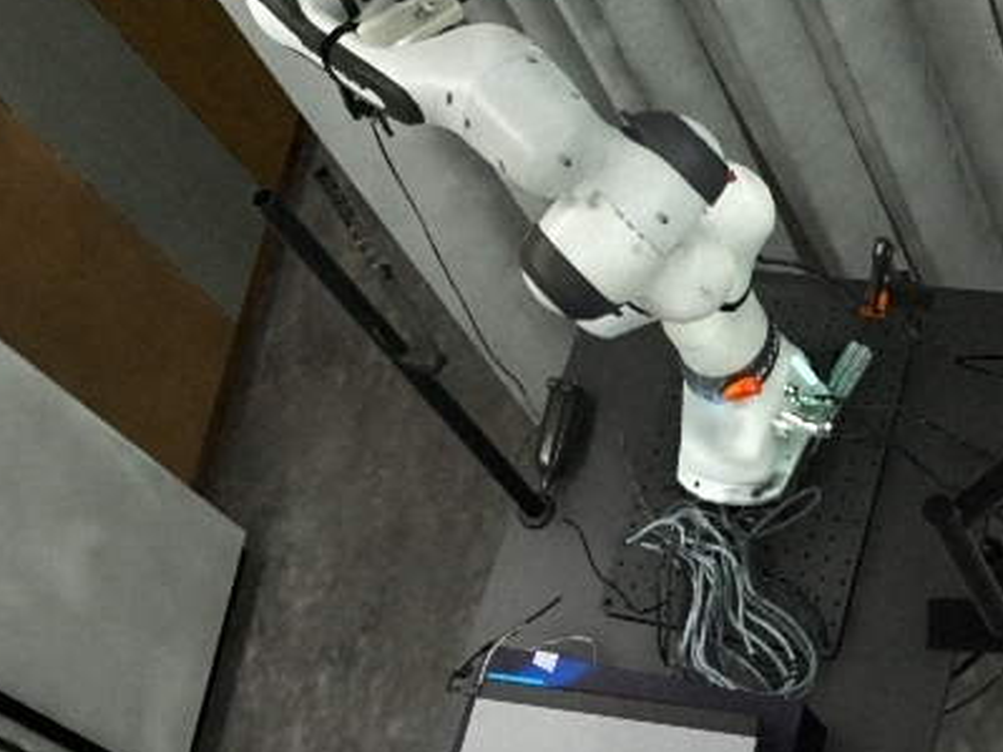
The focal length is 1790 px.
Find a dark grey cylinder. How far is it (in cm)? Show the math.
Position in the image: (561, 406)
Opposite edges: (549, 487), (567, 382)
Span in pixels = √((567 − 549)² + (487 − 382)²) = 107 px
True span ≈ 13.8 cm
Distance from the camera = focal length × true span ÷ span in pixels = 1790 × 13.8 ÷ 107 = 230.9 cm
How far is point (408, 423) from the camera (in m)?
3.465
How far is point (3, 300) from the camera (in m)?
3.008
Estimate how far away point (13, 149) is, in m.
3.062
